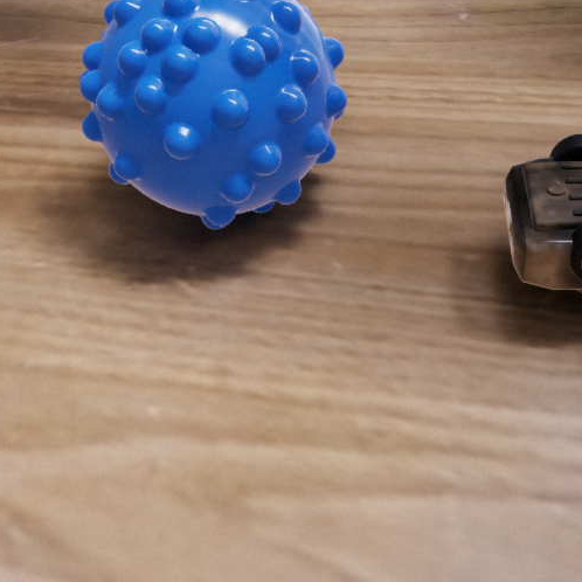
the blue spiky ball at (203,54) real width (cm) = 5
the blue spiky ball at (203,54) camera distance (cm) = 17
